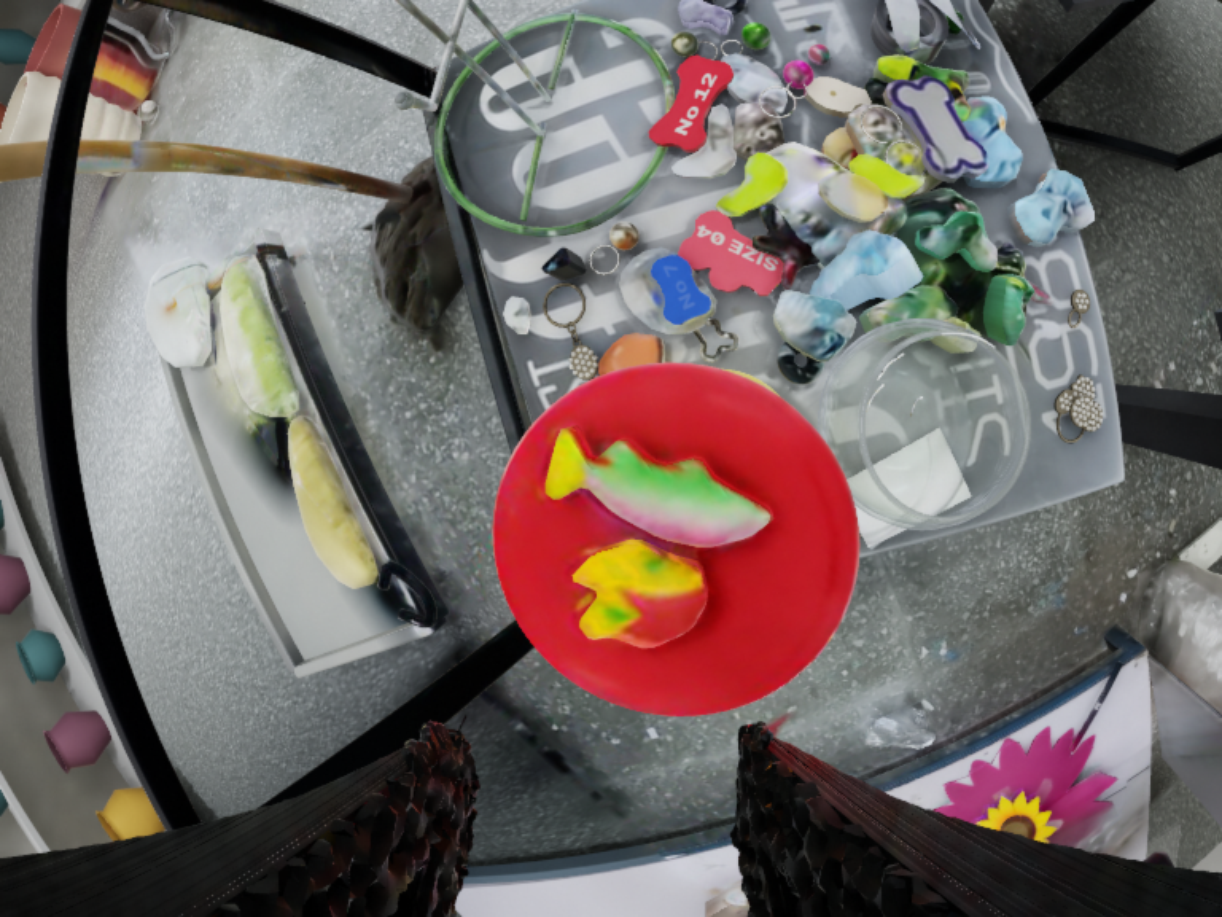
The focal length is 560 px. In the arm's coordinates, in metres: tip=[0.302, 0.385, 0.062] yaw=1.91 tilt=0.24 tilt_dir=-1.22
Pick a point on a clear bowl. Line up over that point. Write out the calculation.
Clear bowl: pixel (923, 429)
Going straight down, the gripper lands at: (657, 631)
Error right in the image: about 0.106 m
Error up in the image: about 0.031 m
Image right, in the arm's axes = (cos(yaw), sin(yaw)) = (cos(1.91), sin(1.91)) = (-0.333, 0.943)
Image up, in the arm's axes = (-sin(yaw), cos(yaw)) = (-0.943, -0.333)
Move = error right * image right + error up * image up = 0.106 * (-0.333, 0.943) + 0.031 * (-0.943, -0.333) = (-0.065, 0.090) m
Target = tip + move = (0.302, 0.385) + (-0.065, 0.090) = (0.237, 0.475) m
Distance to move = sqrt((-0.065)^2 + 0.090^2) = 0.111 m
Lined up before moving (within 0.02 m)? 0.111 >= 0.02, so no
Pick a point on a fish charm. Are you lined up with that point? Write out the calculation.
Fish charm: pixel (629, 605)
Going straight down, the gripper lands at: (657, 631)
Error right in the image: about -0.006 m
Error up in the image: about 0.006 m
Image right, in the arm's axes = (cos(yaw), sin(yaw)) = (cos(1.91), sin(1.91)) = (-0.333, 0.943)
Image up, in the arm's axes = (-sin(yaw), cos(yaw)) = (-0.943, -0.333)
Move = error right * image right + error up * image up = -0.006 * (-0.333, 0.943) + 0.006 * (-0.943, -0.333) = (-0.004, -0.008) m
Target = tip + move = (0.302, 0.385) + (-0.004, -0.008) = (0.298, 0.377) m
Distance to move = sqrt((-0.004)^2 + (-0.008)^2) = 0.009 m
Lined up (within 0.02 m)? 0.009 < 0.02, so yes
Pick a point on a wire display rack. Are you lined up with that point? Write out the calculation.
Wire display rack: pixel (635, 191)
Going straight down, the gripper lands at: (657, 631)
Error right in the image: about -0.038 m
Error up in the image: about 0.147 m
Image right, in the arm's axes = (cos(yaw), sin(yaw)) = (cos(1.91), sin(1.91)) = (-0.333, 0.943)
Image up, in the arm's axes = (-sin(yaw), cos(yaw)) = (-0.943, -0.333)
Move = error right * image right + error up * image up = -0.038 * (-0.333, 0.943) + 0.147 * (-0.943, -0.333) = (-0.126, -0.085) m
Target = tip + move = (0.302, 0.385) + (-0.126, -0.085) = (0.176, 0.300) m
Distance to move = sqrt((-0.126)^2 + (-0.085)^2) = 0.152 m
Lined up (within 0.02 m)? 0.152 >= 0.02, so no
